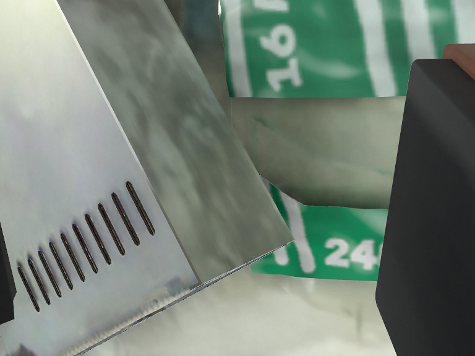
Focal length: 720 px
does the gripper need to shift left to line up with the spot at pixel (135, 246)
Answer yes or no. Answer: yes
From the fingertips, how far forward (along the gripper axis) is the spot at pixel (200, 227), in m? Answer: 0.061 m
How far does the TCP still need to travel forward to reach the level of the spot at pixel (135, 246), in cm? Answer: 10.9 cm
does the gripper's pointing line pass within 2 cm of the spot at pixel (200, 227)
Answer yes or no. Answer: no
